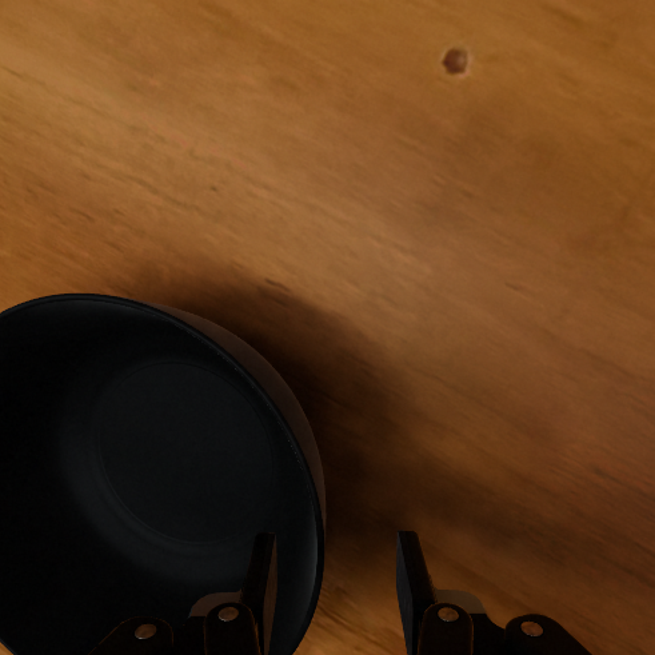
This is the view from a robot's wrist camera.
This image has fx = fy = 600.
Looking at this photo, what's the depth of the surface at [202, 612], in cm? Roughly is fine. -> 15 cm
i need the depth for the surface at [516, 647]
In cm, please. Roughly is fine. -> 13 cm
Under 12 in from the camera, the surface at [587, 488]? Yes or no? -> yes
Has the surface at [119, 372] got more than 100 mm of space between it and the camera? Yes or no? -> yes
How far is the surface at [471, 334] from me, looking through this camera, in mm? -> 237 mm
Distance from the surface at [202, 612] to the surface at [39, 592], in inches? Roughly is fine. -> 6 in
